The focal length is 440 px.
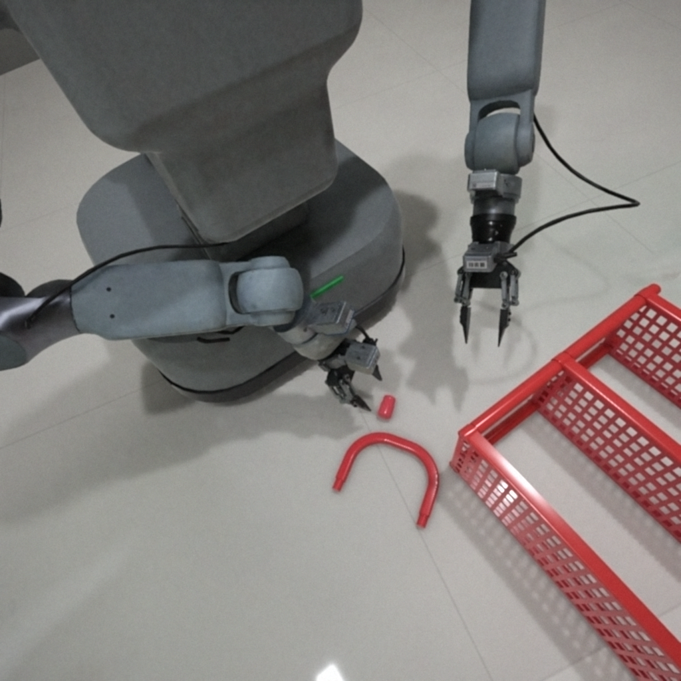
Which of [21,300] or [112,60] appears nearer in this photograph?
[112,60]

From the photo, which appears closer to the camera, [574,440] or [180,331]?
[180,331]

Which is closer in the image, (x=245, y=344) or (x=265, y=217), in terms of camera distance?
(x=265, y=217)

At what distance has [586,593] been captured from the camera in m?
0.58

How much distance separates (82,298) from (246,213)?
227 mm

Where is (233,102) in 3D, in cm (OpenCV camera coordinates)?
(-10.2, -22.5, 41.5)

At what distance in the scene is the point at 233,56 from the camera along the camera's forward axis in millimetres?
383

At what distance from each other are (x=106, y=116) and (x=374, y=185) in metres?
0.55

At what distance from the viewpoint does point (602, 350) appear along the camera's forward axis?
0.84 m

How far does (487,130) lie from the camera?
0.63 meters

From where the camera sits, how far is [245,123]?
448mm

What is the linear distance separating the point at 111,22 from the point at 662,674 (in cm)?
85.7

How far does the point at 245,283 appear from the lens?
59.6cm

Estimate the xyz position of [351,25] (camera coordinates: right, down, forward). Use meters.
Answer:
(0.011, -0.307, 0.426)

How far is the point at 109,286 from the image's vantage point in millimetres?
543

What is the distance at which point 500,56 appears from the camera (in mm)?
616

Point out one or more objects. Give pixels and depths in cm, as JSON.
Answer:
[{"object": "red curved handle", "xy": [426, 513], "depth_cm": 73.2}, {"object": "red plastic rack", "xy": [539, 380], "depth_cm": 66.2}]

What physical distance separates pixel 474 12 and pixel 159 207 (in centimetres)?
63.1
